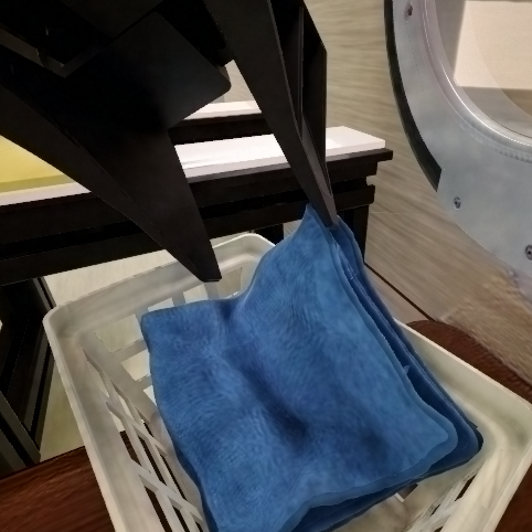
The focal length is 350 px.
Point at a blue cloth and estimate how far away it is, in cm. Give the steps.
Location: (268, 406)
Edges: (180, 464), (398, 325)
Apparent size = √((398 - 180)² + (464 - 325)²) = 259 px
Physical size ≈ 9.6 cm
Depth = focal length × physical size / apparent size = 350 × 9.6 / 259 = 13.0 cm
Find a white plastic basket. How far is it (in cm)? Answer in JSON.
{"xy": [73, 346], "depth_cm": 13.4}
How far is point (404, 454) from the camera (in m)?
0.115
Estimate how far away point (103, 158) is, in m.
0.118
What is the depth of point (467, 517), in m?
0.085
